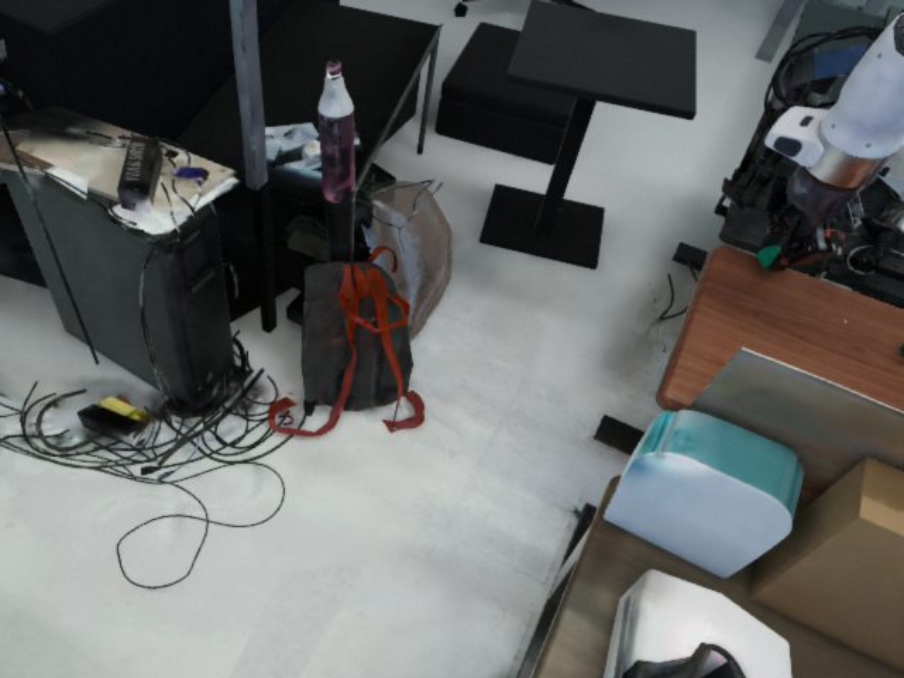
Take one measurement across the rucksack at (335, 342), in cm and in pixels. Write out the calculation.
Actual size: about 36.3 cm
Edges: (324, 262), (346, 411)
Size in the image = sqrt((346 - 324)^2 + (411 - 262)^2) = 151 px
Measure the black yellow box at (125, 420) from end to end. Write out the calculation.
Actual size: about 15.1 cm
Edges: (88, 405), (150, 431)
Size in the image = sqrt((150 - 88)^2 + (431 - 405)^2) = 67 px
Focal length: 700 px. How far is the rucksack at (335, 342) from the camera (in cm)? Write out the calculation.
Distance from the camera = focal length * actual size / size in the image = 700 * 36.3 / 151 = 168.3 cm
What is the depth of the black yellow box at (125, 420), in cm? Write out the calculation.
Distance from the camera = focal length * actual size / size in the image = 700 * 15.1 / 67 = 157.8 cm
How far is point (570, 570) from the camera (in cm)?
130.5
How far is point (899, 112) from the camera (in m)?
0.746
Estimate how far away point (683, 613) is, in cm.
75.3
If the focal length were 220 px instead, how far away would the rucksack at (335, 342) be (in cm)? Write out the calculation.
Distance from the camera = focal length * actual size / size in the image = 220 * 36.3 / 151 = 52.9 cm
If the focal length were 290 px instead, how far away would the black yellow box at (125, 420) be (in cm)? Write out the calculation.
Distance from the camera = focal length * actual size / size in the image = 290 * 15.1 / 67 = 65.4 cm
